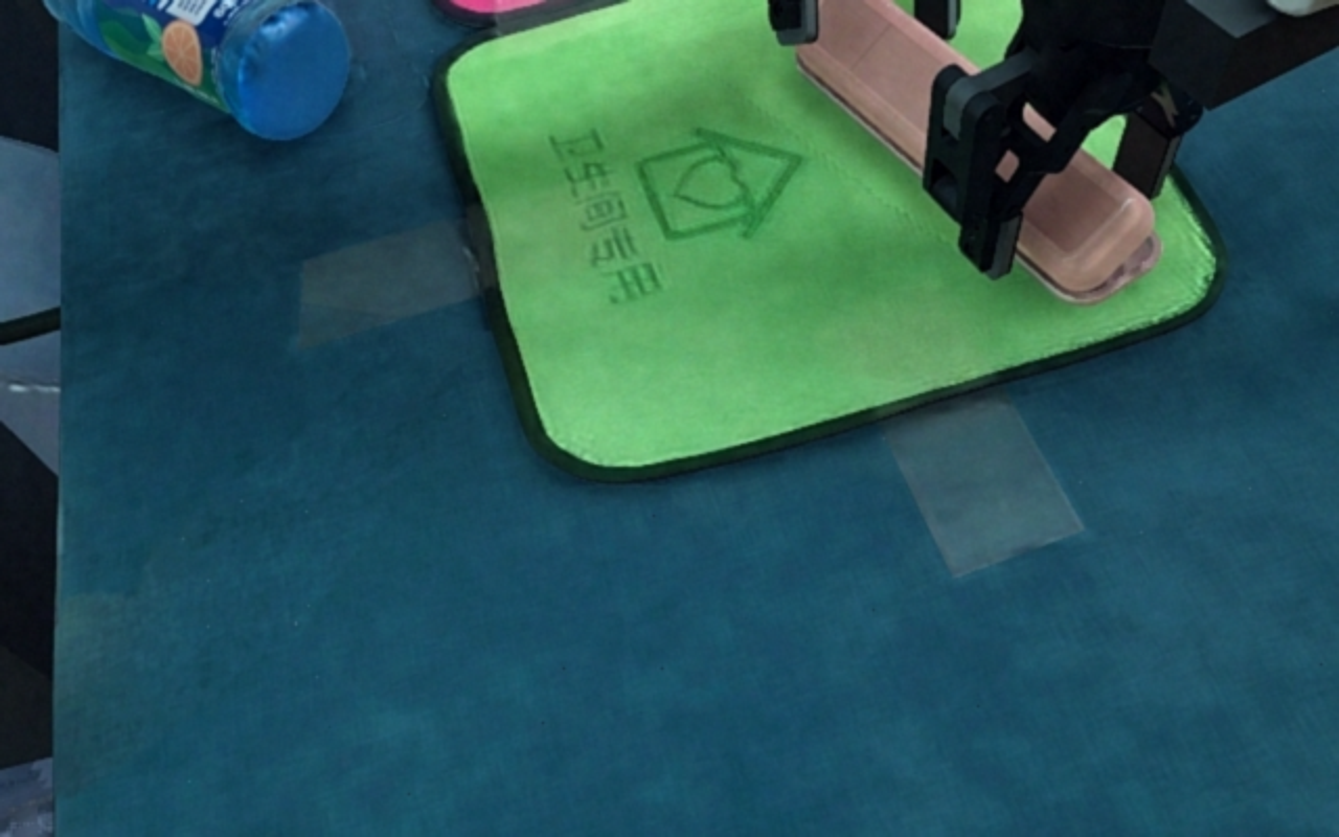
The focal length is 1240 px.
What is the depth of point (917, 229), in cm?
54.0
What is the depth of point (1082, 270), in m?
0.486
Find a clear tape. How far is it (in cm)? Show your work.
Pixel: (976, 490)
Edge pixels: (918, 507), (1039, 448)
Size in pixels = √((1039 − 918)² + (507 − 448)²) = 135 px
Actual size ≈ 5.3 cm
Distance = focal length × actual size / size in pixels = 1240 × 5.3 / 135 = 48.7 cm
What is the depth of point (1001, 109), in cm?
41.2
